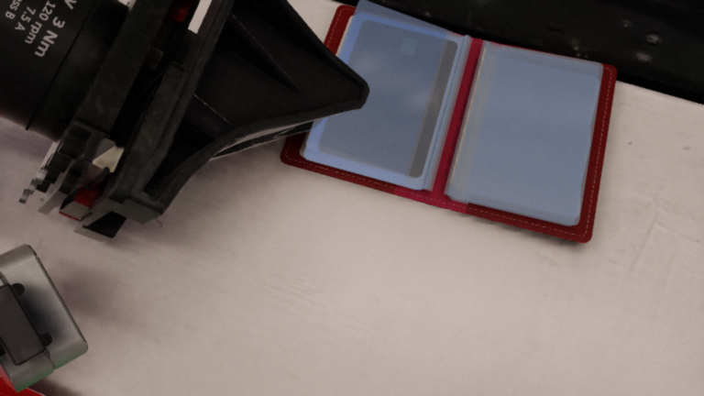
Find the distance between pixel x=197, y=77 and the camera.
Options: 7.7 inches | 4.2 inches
7.7 inches

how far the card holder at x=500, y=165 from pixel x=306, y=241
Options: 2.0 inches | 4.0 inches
4.0 inches

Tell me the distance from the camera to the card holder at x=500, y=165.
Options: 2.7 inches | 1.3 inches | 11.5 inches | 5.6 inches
11.5 inches

